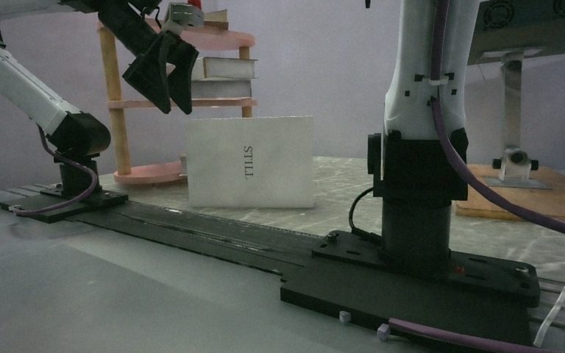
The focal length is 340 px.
**The pink shelf seen at (111, 82) — depth, in cm?**
approximately 73.8 centimetres

**The white book seen at (224, 171) — depth, in cm?**
approximately 59.0 centimetres

**The surface at (202, 335) — depth, in cm?**
approximately 25.7 centimetres

**The surface at (422, 218) — depth, in cm?**
approximately 29.8 centimetres

**The surface at (241, 269) — depth, in cm?**
approximately 36.0 centimetres

